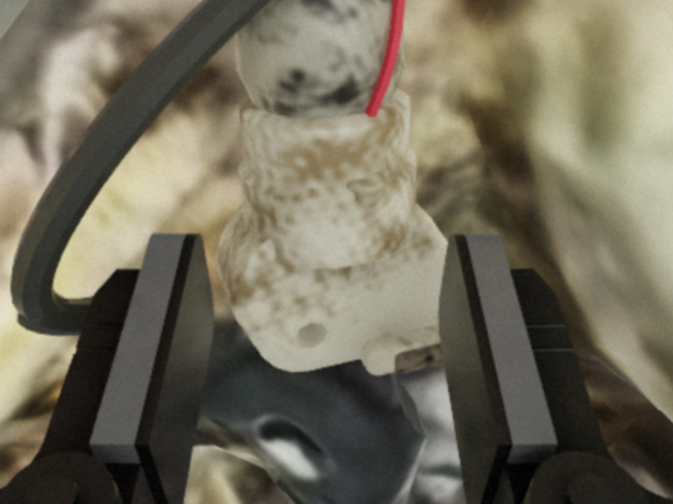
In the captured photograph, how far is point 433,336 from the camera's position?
5.40 inches

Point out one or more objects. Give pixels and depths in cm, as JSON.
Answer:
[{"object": "dirty off-white component", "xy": [365, 292], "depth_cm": 13.1}]

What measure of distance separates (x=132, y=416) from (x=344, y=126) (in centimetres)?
5.3

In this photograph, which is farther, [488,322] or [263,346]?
[263,346]

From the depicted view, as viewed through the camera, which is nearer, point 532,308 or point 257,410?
point 532,308

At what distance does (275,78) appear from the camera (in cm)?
10.8

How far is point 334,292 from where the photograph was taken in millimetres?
129

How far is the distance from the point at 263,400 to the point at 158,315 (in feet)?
0.243

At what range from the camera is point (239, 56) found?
0.374ft

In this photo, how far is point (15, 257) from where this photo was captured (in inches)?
3.88

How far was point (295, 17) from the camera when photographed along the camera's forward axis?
4.04 inches

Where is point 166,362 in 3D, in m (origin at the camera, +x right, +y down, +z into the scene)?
(-0.021, 0.013, 0.087)

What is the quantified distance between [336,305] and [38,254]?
0.176 ft

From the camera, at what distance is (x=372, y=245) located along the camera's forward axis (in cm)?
12.0

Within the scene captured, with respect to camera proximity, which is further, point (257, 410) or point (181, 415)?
point (257, 410)

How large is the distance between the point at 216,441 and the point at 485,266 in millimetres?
105

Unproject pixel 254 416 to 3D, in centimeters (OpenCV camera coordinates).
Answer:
(-1.9, 3.8, 16.7)

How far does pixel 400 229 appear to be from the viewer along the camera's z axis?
123mm
